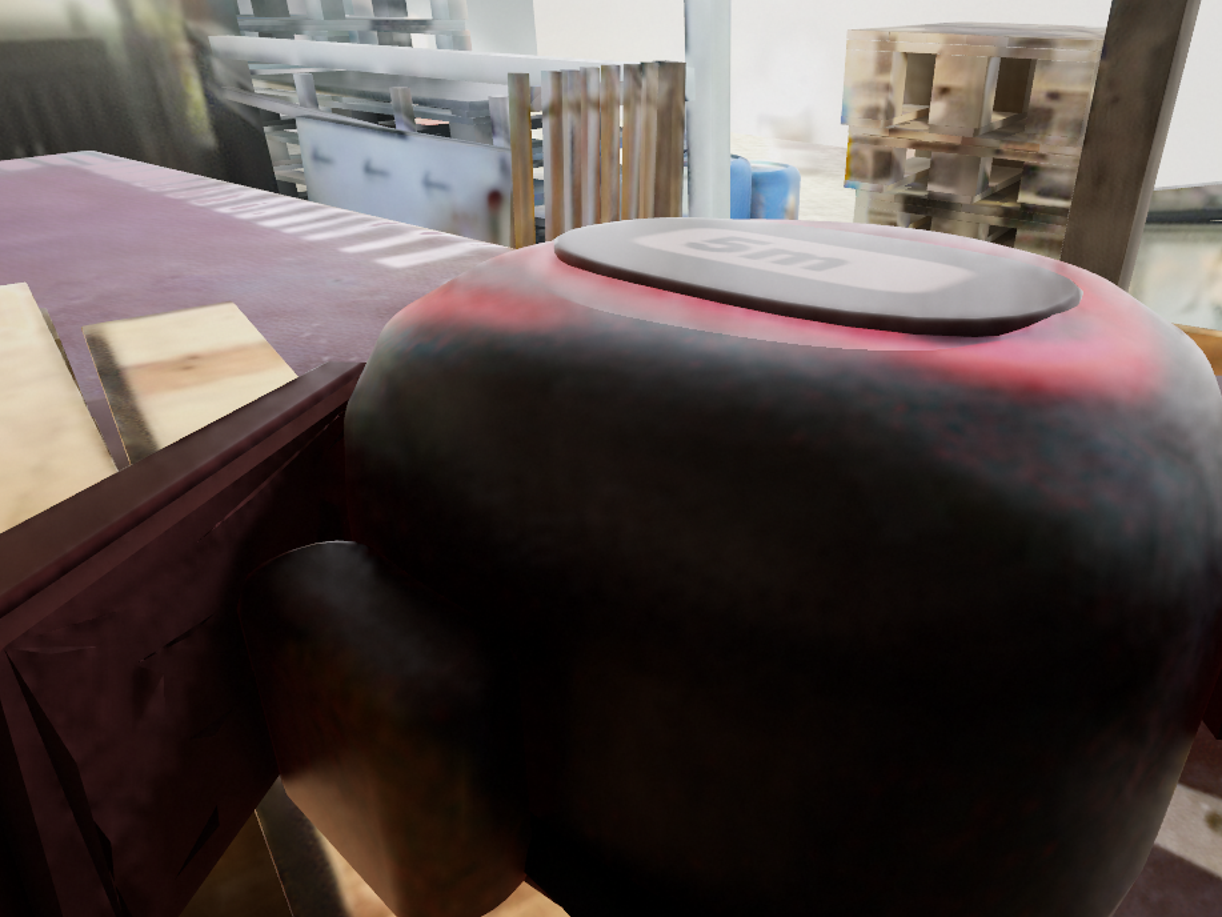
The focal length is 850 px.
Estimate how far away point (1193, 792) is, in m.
0.348
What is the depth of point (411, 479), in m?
0.052
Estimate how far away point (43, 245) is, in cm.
102.8
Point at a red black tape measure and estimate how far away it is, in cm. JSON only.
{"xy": [768, 669], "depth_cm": 4.1}
